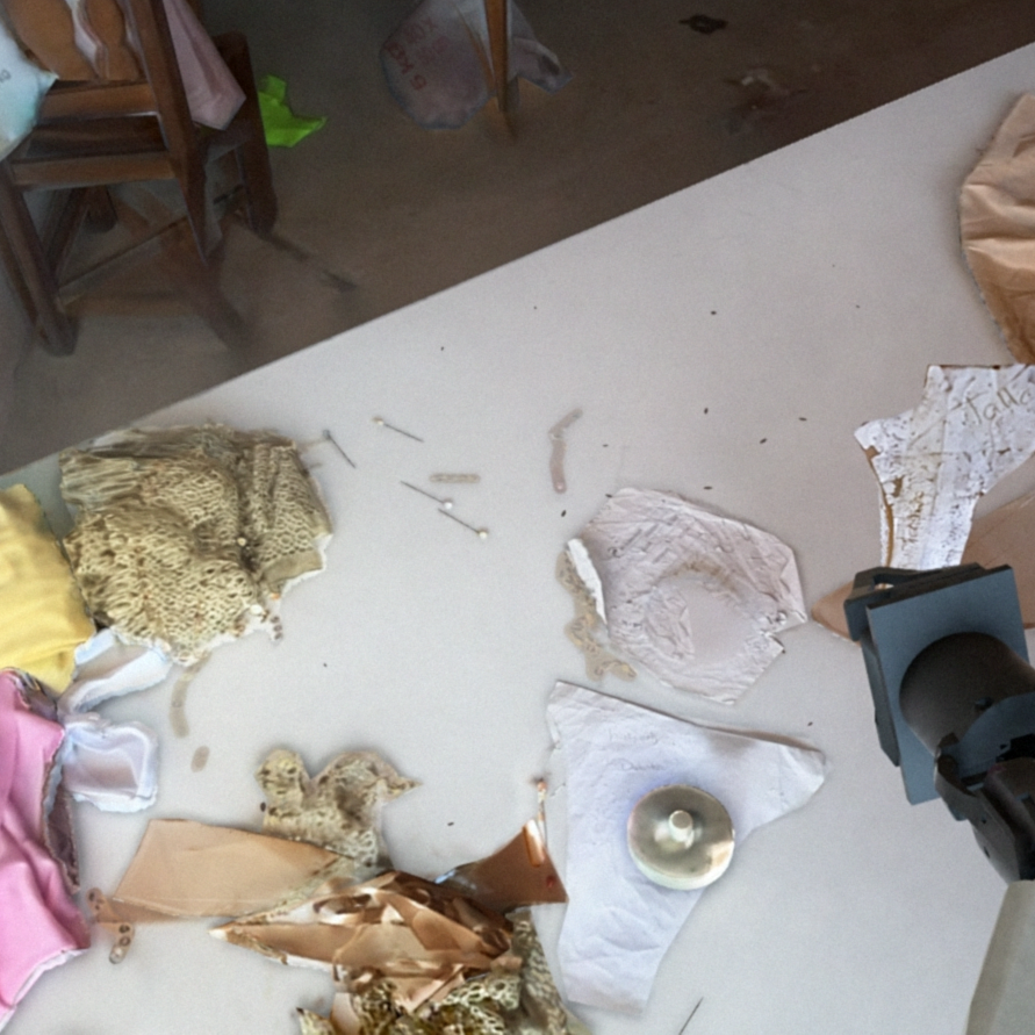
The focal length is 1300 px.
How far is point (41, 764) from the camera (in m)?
0.918
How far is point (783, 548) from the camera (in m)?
1.010
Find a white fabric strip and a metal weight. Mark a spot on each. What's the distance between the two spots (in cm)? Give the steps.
White fabric strip: pixel (98, 763), depth ≈ 94.3 cm
Metal weight: pixel (682, 855), depth ≈ 83.7 cm
Difference across the image ≈ 40.6 cm
Depth difference = 94.3 - 83.7 = 10.6 cm
Total distance = √(difference across the image² + depth difference²) = √(40.6² + 10.6²) = 42.0 cm
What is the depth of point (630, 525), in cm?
104.3
